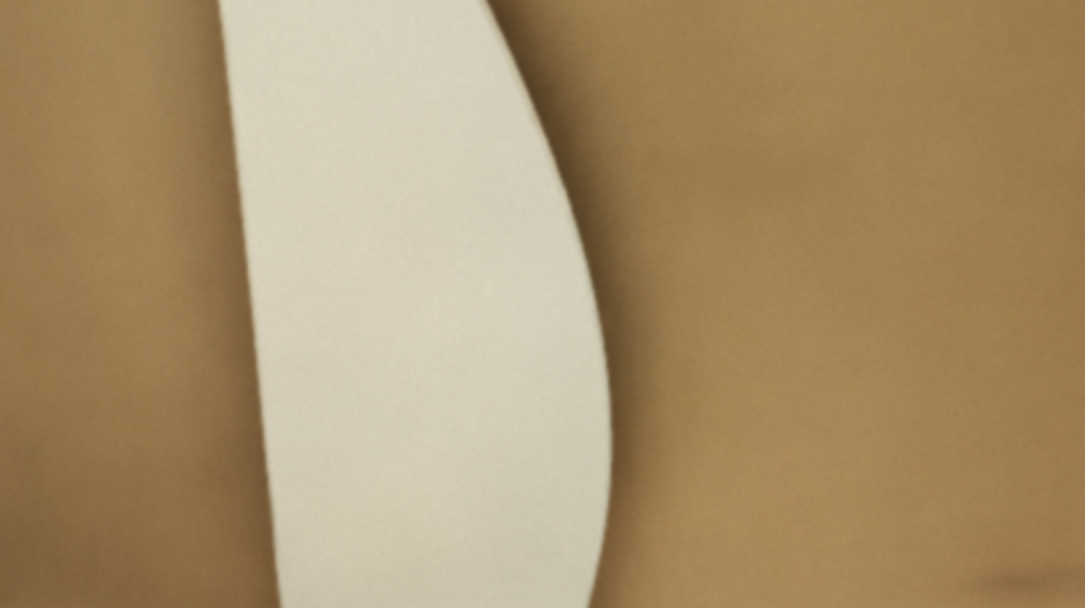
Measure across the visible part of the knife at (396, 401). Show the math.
Actual size ≈ 2.3 cm
Edges: (261, 404), (608, 398)
Apparent size = √((608 - 261)² + (404 - 398)²) = 347 px
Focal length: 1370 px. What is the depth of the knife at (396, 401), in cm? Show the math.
Depth = focal length × actual size / apparent size = 1370 × 2.3 / 347 = 9.1 cm
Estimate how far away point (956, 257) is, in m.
0.106
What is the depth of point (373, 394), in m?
0.091
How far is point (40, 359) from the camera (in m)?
0.110
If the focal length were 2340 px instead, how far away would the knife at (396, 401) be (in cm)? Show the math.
Depth = focal length × actual size / apparent size = 2340 × 2.3 / 347 = 15.5 cm
